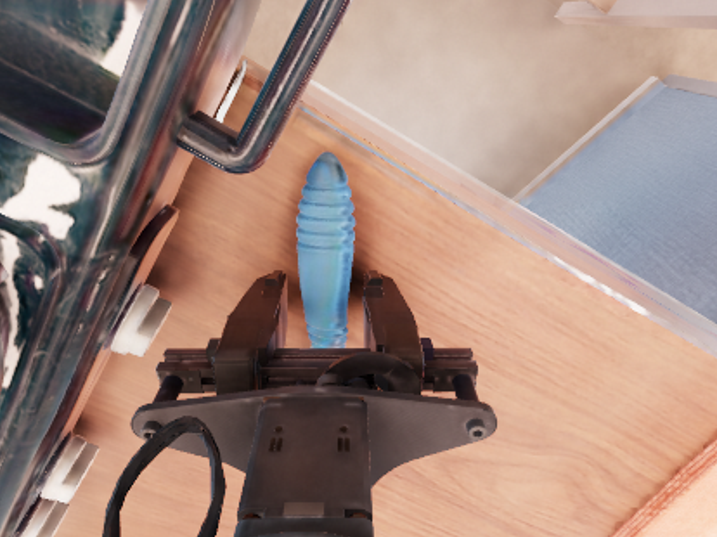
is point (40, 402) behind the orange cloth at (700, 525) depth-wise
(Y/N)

N

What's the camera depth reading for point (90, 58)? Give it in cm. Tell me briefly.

About 14.0 cm from the camera.

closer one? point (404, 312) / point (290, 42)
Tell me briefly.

That's point (290, 42).

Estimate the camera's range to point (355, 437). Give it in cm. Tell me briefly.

Point (355, 437) sits about 11.9 cm away.

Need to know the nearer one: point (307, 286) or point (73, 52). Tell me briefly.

The closer one is point (73, 52).

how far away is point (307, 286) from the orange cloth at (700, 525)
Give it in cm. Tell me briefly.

They're about 24.8 cm apart.

